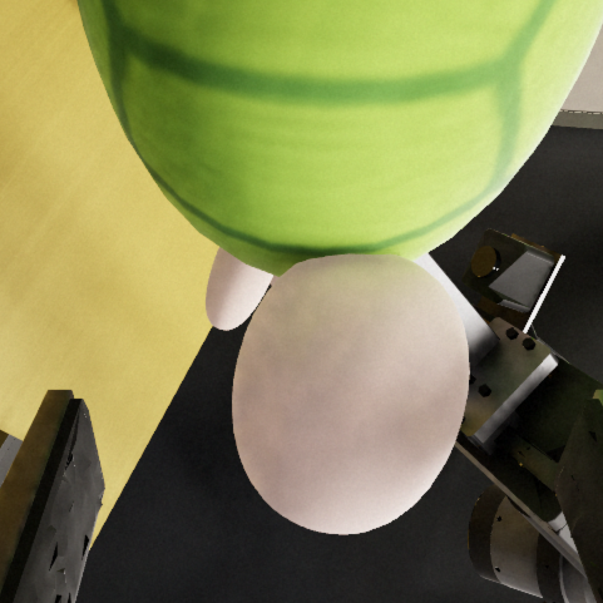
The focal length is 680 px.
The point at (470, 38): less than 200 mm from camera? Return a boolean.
true
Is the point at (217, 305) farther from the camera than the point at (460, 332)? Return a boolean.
true
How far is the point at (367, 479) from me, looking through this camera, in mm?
114 mm
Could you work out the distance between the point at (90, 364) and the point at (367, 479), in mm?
724 mm
